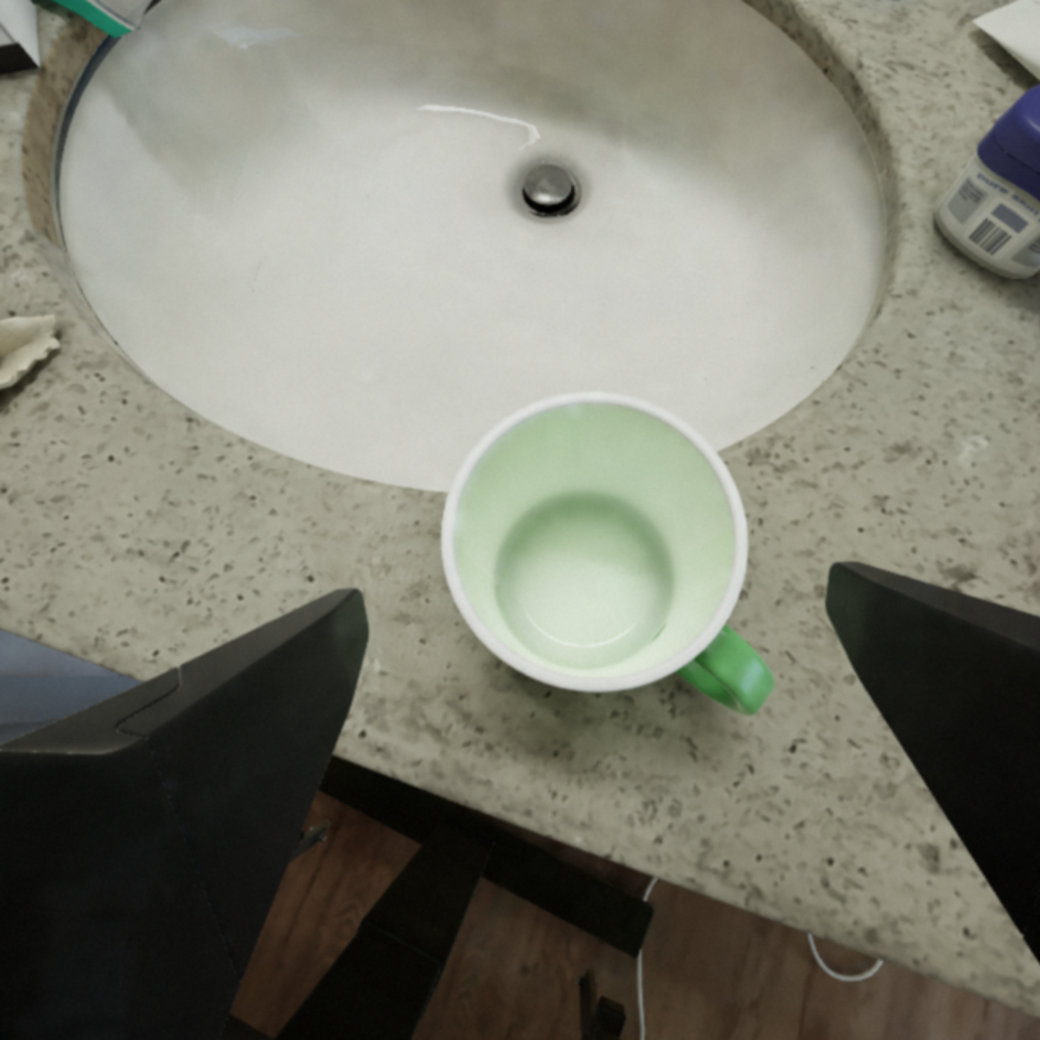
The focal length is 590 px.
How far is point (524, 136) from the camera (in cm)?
45.2
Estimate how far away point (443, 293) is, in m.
0.407
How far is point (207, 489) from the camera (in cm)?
23.7
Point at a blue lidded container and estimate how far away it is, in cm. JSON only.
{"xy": [990, 212], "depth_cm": 24.4}
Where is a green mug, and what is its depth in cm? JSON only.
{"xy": [622, 532], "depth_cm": 22.8}
